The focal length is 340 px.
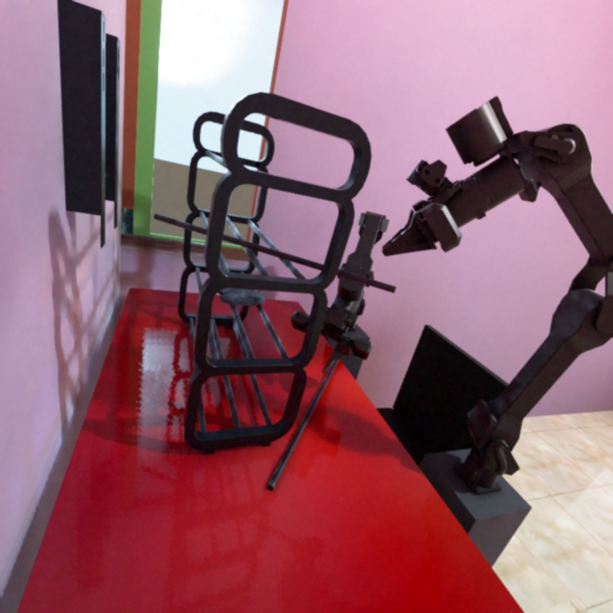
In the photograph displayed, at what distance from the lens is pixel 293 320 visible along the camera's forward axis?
75.4 cm

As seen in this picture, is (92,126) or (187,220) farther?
(187,220)

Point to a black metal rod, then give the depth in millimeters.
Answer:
[274,479], 539 millimeters

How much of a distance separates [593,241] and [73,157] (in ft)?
2.385

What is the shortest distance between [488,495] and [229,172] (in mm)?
696

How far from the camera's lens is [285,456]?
1.923ft

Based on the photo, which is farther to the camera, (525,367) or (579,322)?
(525,367)

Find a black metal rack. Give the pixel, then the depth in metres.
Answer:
(346,129), 0.410 metres

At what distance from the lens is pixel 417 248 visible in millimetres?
499

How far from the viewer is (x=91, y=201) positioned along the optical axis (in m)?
0.495

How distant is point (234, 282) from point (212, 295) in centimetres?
3.2

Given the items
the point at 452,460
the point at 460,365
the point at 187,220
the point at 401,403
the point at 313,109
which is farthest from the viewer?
the point at 401,403

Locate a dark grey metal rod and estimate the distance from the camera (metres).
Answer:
[277, 252], 0.585 metres

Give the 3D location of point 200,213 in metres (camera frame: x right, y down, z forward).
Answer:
(-0.253, -0.222, 0.813)

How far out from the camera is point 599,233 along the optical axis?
1.525 feet

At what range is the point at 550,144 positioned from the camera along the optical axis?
0.418 metres

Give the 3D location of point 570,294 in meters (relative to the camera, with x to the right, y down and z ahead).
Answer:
(0.418, -0.018, 0.539)

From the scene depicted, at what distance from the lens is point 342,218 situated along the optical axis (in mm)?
467

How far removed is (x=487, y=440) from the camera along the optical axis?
583 mm

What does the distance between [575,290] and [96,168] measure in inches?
29.27
